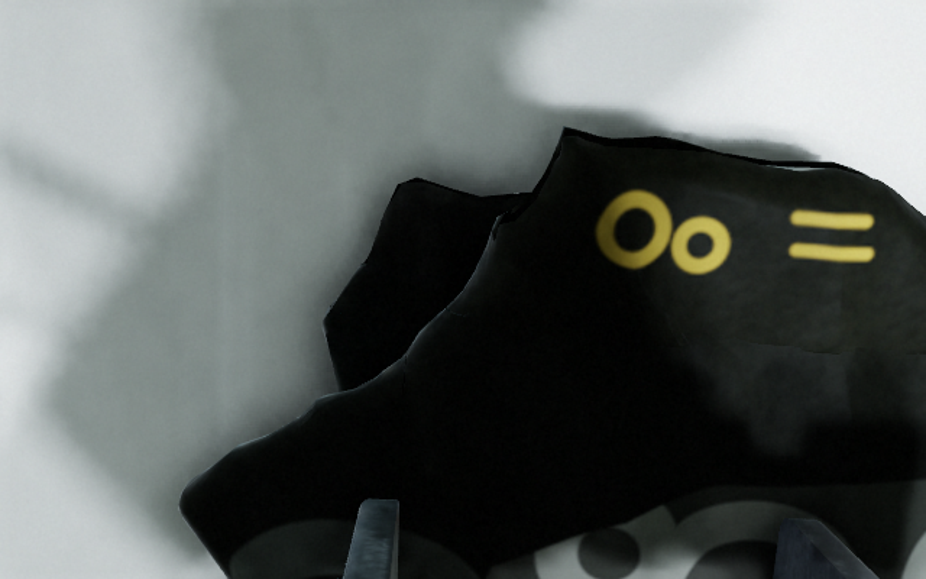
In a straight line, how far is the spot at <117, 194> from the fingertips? 4.4 inches
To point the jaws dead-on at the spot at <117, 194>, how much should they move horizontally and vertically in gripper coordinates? 3.6 inches left / 2.5 inches up
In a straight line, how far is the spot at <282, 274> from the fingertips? 3.1 inches
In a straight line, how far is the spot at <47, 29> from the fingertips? 5.6 inches
